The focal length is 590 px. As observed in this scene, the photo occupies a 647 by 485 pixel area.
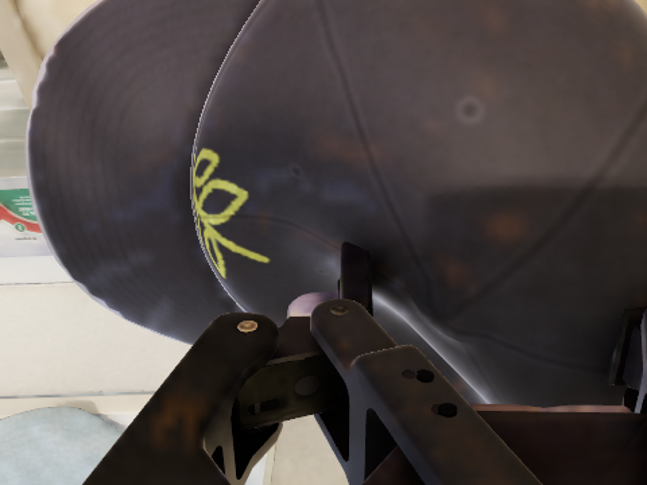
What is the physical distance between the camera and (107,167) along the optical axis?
22.5 cm

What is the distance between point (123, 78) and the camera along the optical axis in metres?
0.217

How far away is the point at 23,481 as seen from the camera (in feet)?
1.506

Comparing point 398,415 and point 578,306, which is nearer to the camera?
point 398,415

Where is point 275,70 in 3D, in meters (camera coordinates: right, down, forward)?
(-0.014, -0.050, 0.172)

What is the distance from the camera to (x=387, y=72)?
145mm

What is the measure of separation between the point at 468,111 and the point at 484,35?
0.019 meters

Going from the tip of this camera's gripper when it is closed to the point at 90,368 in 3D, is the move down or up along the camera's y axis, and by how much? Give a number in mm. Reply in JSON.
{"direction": "down", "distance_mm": 102}

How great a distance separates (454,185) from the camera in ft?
0.430

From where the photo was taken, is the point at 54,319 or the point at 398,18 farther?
the point at 54,319

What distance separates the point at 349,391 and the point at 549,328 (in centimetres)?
5.4

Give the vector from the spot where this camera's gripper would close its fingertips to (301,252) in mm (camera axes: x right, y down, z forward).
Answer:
(-47, -4, 17)

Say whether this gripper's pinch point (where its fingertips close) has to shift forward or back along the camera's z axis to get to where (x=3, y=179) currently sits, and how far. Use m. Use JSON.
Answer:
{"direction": "forward", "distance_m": 0.366}

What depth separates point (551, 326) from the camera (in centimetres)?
13.1

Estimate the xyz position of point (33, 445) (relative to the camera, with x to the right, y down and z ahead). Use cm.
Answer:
(-21.3, 14.9, 44.5)

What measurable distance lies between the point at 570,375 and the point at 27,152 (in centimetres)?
21.7

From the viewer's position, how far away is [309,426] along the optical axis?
1.472 ft

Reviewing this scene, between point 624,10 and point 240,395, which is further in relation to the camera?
point 624,10

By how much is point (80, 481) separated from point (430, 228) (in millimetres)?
427

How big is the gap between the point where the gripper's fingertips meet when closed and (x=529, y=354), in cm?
3.8

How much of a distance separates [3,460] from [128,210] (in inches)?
12.82

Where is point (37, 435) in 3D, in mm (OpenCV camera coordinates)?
(-209, 142, 443)

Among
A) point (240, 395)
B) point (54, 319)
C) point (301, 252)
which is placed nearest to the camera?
point (240, 395)

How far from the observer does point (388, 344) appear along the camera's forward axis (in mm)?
109

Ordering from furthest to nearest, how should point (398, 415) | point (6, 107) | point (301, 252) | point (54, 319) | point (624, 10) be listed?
1. point (6, 107)
2. point (54, 319)
3. point (301, 252)
4. point (624, 10)
5. point (398, 415)

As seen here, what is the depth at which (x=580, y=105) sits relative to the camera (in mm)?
123

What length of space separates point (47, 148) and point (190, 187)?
0.070m
